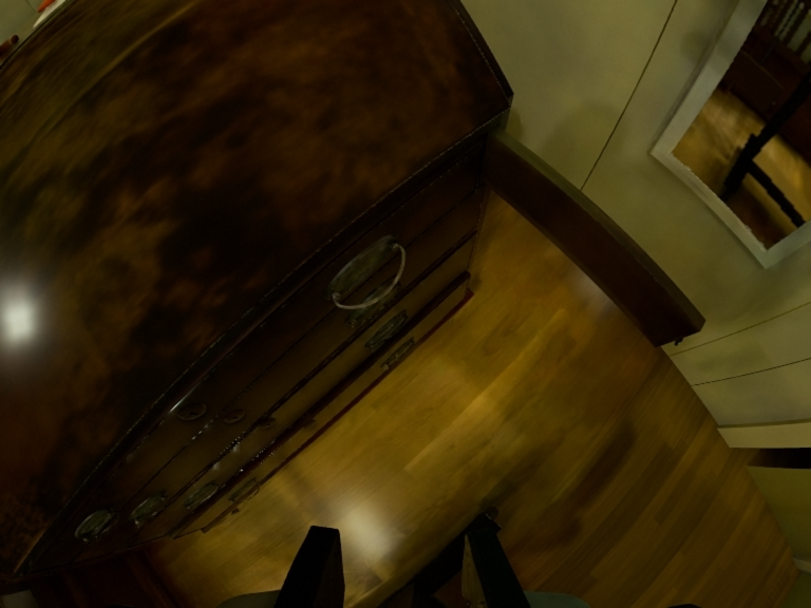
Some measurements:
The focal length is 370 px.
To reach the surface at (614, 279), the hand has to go right.
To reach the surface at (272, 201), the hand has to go left.
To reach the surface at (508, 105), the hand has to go right.
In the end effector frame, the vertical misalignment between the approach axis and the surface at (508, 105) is 29.6 centimetres up.
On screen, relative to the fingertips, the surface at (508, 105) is higher.
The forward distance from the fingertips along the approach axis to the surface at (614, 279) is 30.7 centimetres.
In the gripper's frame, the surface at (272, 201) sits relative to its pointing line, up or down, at 16.0 centimetres up.
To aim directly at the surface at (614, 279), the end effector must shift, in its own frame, up.
